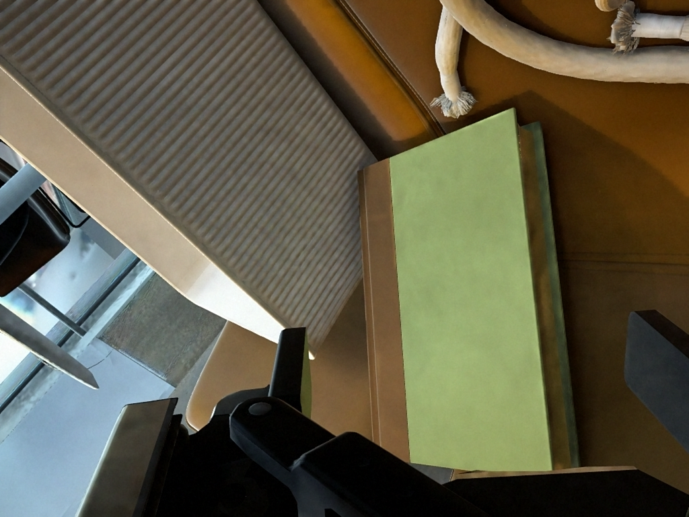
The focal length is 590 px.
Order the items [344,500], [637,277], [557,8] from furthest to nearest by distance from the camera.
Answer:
[637,277] > [557,8] > [344,500]

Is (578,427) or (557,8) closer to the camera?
(557,8)

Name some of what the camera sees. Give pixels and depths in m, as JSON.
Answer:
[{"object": "thick white rope", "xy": [497, 29], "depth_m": 0.322}]

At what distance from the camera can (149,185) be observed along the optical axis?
1.234 ft

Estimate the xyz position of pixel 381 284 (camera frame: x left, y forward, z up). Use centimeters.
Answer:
(-2.8, 43.8, -1.9)

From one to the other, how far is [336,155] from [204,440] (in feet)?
1.21

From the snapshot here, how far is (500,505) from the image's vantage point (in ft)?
0.30

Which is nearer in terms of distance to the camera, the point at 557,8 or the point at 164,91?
the point at 557,8

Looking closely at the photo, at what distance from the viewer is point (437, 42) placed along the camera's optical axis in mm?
352

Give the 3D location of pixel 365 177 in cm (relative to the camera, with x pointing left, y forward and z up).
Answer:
(-1.6, 46.1, 6.3)

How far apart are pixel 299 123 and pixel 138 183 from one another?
0.13m

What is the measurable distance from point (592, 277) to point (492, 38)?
0.595 ft

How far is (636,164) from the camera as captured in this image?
36.5 centimetres

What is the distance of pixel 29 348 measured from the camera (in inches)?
44.25

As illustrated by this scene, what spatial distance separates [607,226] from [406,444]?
0.20 m

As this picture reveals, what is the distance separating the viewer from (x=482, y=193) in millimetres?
374

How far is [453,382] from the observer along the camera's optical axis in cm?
38.0

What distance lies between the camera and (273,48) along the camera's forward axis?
0.42 metres
